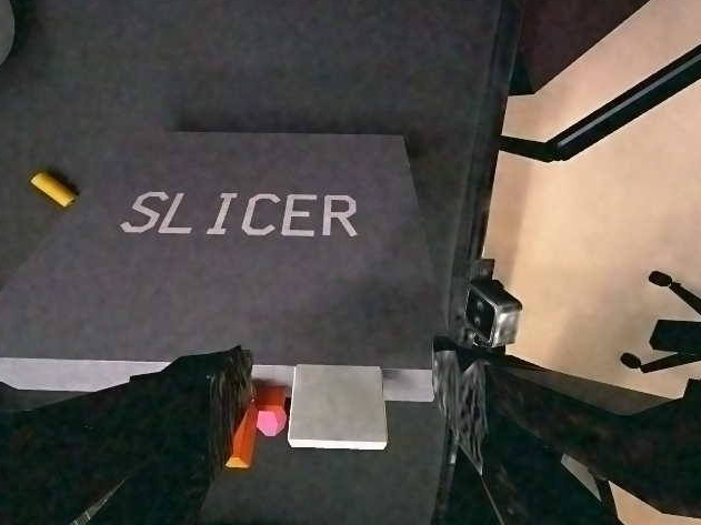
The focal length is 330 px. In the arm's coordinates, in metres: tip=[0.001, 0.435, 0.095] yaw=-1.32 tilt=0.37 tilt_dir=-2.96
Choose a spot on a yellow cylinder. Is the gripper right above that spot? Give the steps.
Yellow cylinder: at (42, 180)
Going straight down, the gripper lands at: (341, 247)
Error right in the picture ≈ -0.272 m
Error up in the picture ≈ 0.010 m
Picture right, in the arm's axes = (cos(yaw), sin(yaw)) = (cos(-1.32), sin(-1.32)) = (0.248, -0.969)
Picture up, in the arm's axes = (-sin(yaw), cos(yaw)) = (0.969, 0.248)
Move = error right × picture right + error up × picture up = -0.272 × (0.248, -0.969) + 0.010 × (0.969, 0.248) = (-0.058, 0.266) m
New position = tip + move = (0.001, 0.435) + (-0.058, 0.266) = (-0.057, 0.701) m
Distance to move = √((-0.058)² + 0.266²) = 0.272 m
Lined up (within 0.02 m)? 0.272 ≥ 0.02, so no
